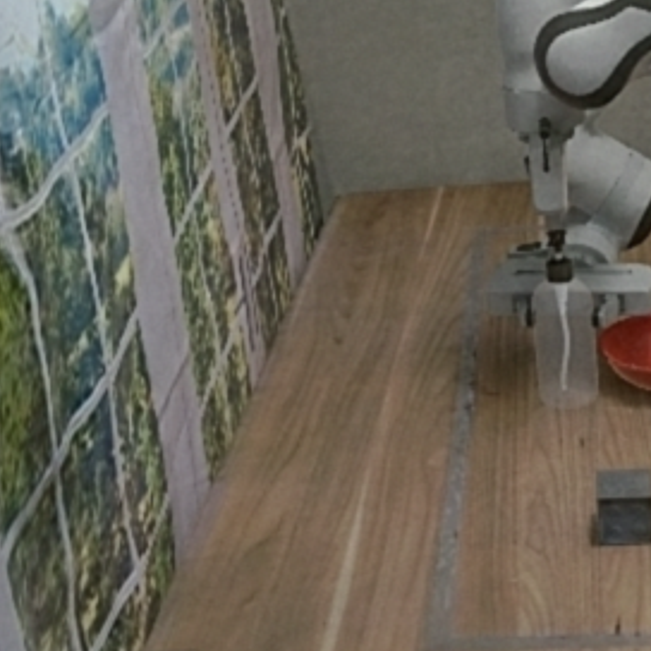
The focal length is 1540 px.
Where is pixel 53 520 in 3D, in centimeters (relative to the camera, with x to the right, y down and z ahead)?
(-20.9, 15.0, 123.4)

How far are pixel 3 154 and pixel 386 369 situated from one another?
876mm

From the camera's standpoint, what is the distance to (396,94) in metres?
2.495

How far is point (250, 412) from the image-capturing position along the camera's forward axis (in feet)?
6.118

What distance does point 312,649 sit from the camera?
141.2 cm

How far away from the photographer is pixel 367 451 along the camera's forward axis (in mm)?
1738

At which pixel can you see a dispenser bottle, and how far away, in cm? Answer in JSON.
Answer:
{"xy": [558, 305], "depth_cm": 170.3}

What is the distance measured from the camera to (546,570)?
1471mm

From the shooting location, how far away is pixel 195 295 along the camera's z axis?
66.43 inches

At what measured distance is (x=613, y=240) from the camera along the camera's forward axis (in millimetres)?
1866

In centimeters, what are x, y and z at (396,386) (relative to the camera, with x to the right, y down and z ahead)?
(8.6, 7.4, 187.7)

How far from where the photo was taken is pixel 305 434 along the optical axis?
1795mm

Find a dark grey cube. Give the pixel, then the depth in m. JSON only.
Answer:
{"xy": [616, 503], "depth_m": 1.473}
